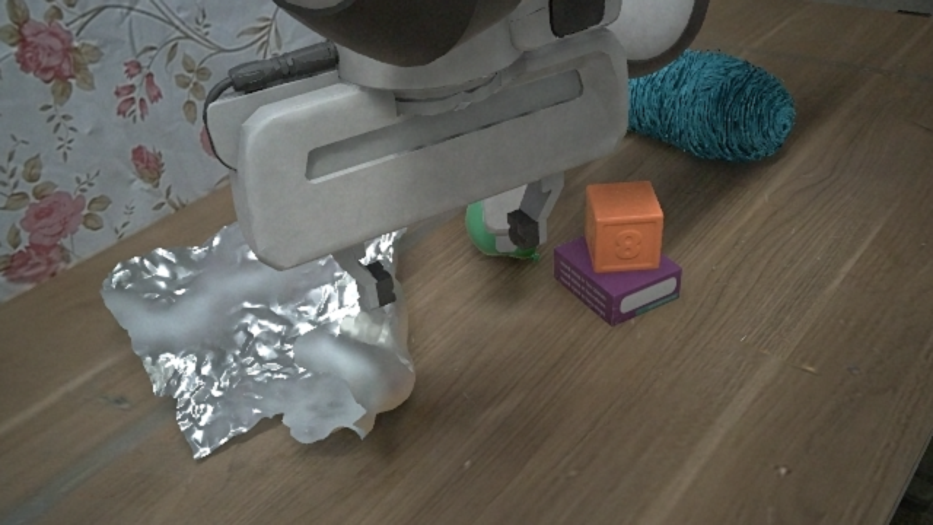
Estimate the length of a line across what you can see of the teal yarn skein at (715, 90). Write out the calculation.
Real span: about 10.8 cm
Edges: (695, 153), (728, 52)
Apparent span = sqrt((728 - 695)^2 + (153 - 52)^2) = 106 px
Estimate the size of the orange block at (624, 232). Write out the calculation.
Real span: about 7.4 cm
Edges: (624, 182), (624, 270)
Apparent span = 270 - 182 = 88 px
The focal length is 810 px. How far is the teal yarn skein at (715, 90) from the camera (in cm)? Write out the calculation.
Distance from the camera = focal length * real span / apparent span = 810 * 10.8 / 106 = 82.5 cm
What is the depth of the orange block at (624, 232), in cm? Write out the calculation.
Distance from the camera = focal length * real span / apparent span = 810 * 7.4 / 88 = 68.1 cm
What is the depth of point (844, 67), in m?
1.034
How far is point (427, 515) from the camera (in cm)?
52.9
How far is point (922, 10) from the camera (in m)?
1.158
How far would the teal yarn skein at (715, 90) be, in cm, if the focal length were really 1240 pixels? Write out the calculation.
Distance from the camera = focal length * real span / apparent span = 1240 * 10.8 / 106 = 126.3 cm
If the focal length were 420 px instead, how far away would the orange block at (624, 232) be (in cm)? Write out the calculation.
Distance from the camera = focal length * real span / apparent span = 420 * 7.4 / 88 = 35.3 cm
